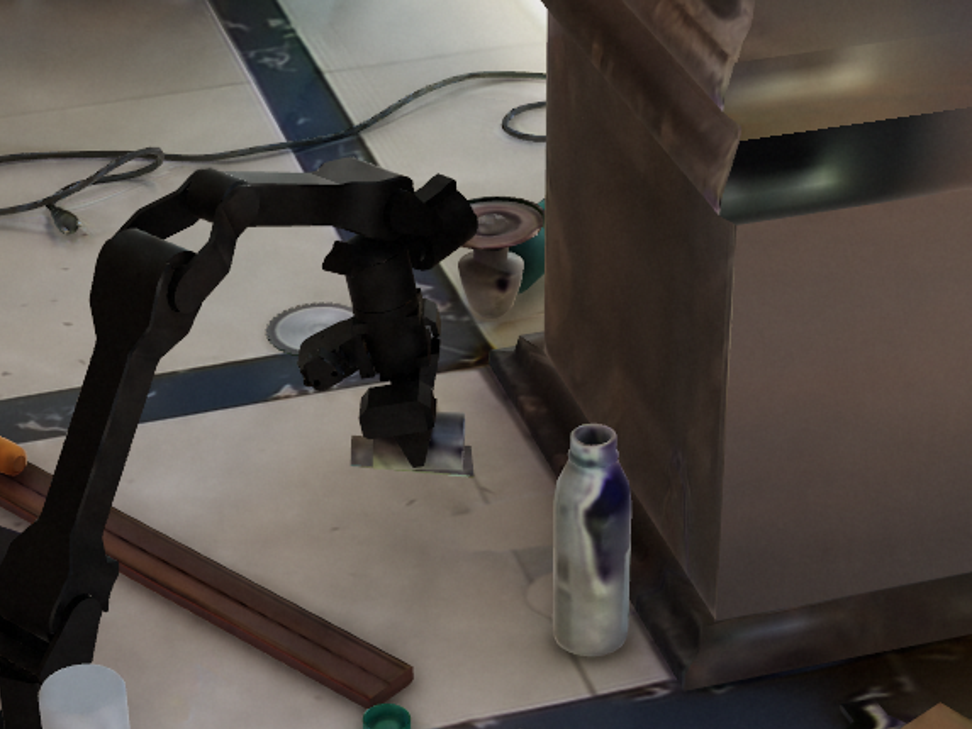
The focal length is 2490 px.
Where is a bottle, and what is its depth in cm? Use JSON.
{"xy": [587, 619], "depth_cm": 201.7}
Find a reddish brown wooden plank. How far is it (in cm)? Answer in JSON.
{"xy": [299, 641], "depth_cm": 204.4}
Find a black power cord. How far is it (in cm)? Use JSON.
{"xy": [65, 217], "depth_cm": 267.2}
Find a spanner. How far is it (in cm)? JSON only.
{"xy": [867, 717], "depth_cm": 195.9}
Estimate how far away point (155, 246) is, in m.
1.87
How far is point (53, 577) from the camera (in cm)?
188.4
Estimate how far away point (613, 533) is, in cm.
197.5
